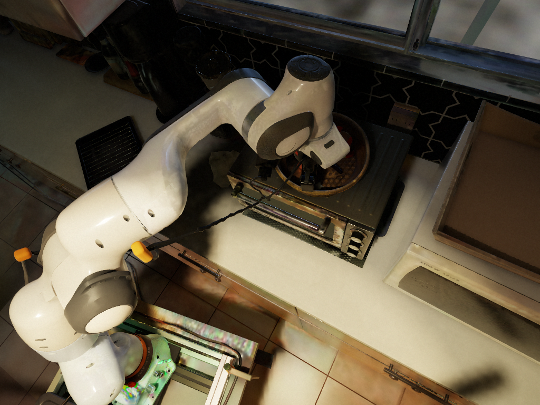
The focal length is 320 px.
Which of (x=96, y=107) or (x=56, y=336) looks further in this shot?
(x=96, y=107)

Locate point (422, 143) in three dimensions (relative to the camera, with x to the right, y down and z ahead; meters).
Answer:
(0.501, -0.196, 1.053)

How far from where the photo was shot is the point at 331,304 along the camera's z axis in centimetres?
93.5

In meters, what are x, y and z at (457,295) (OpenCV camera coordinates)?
(0.410, 0.204, 0.699)

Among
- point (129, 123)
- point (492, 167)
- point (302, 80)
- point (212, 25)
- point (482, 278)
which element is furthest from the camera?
point (129, 123)

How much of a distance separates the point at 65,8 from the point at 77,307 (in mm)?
840

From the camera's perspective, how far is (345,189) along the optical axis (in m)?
0.753

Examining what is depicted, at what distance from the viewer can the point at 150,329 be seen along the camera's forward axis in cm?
107.6

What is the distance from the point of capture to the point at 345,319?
2.991ft

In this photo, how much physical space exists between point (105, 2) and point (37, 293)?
0.873 meters

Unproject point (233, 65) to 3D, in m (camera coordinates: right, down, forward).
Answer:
(-0.137, -0.513, 1.197)

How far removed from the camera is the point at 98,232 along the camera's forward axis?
17.37 inches

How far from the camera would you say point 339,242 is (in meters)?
0.908

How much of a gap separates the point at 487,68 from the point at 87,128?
146.1 centimetres

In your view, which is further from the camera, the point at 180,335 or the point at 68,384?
the point at 180,335

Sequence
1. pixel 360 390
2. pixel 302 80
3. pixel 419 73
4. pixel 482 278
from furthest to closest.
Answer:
pixel 360 390, pixel 419 73, pixel 482 278, pixel 302 80

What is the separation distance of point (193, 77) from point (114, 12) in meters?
0.307

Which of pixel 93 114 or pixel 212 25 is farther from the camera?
pixel 93 114

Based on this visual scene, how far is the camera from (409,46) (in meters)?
0.860

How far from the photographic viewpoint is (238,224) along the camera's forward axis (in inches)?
42.78

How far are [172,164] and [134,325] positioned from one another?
82.6 centimetres

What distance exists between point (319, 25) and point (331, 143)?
54.1 centimetres

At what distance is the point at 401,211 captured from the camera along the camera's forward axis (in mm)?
1036
